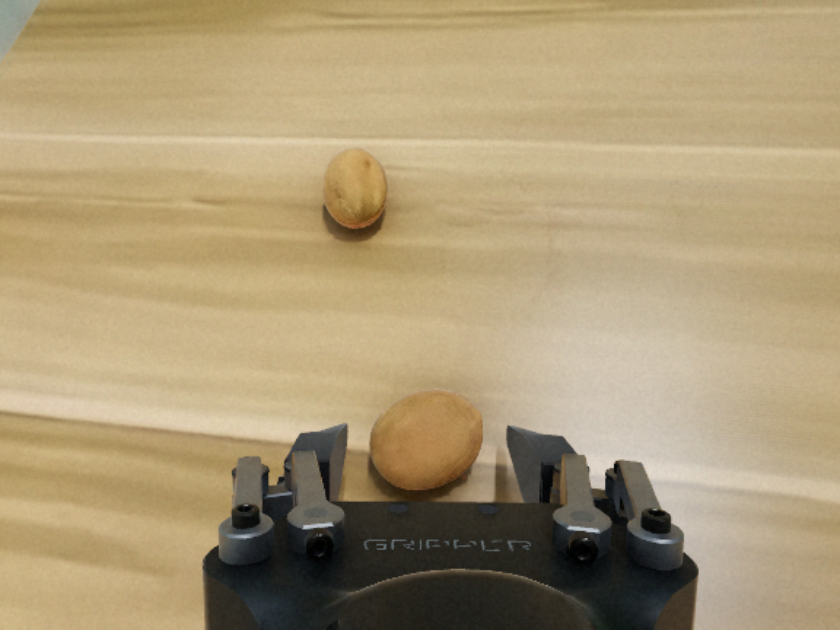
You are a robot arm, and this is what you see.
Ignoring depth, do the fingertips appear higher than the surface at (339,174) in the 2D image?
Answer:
No
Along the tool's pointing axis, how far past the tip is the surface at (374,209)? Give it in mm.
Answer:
63 mm
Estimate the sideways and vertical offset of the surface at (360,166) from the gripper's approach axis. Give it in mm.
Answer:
Left 28 mm; up 103 mm
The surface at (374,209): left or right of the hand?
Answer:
Left
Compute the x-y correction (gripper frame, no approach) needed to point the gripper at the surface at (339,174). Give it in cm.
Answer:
Left 4 cm; up 10 cm
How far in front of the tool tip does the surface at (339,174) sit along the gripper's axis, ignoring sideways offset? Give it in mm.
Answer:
62 mm
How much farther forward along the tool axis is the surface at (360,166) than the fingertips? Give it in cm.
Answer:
6 cm
